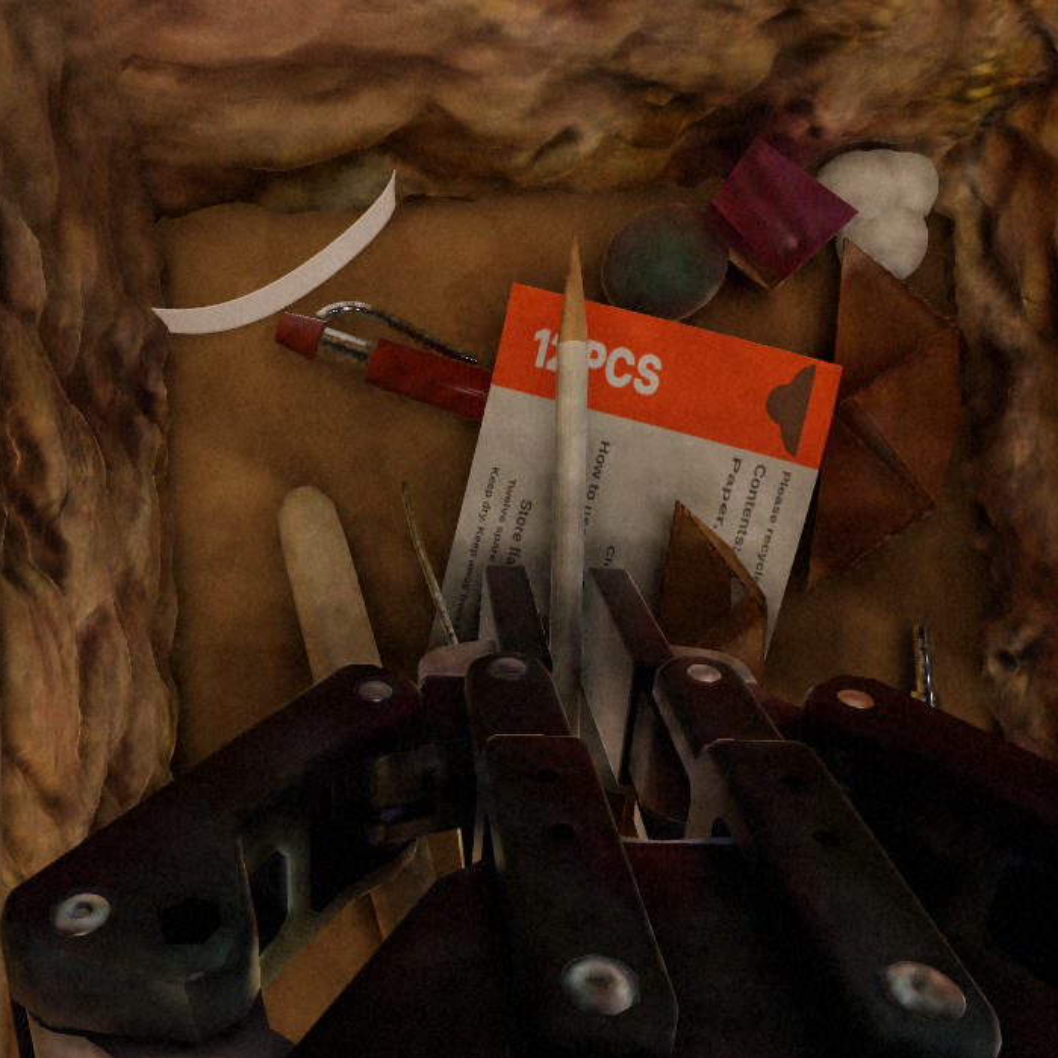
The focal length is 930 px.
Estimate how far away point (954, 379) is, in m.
0.171
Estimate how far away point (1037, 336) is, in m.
0.167
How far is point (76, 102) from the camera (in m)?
0.153
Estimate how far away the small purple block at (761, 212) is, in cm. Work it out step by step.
Physical size ~ 2.1 cm
Edge pixels: (723, 184), (815, 252)
Apparent size = sqrt((815 - 723)**2 + (252 - 184)**2) = 114 px
Distance = focal length * physical size / apparent size = 930 * 2.1 / 114 = 17.1 cm
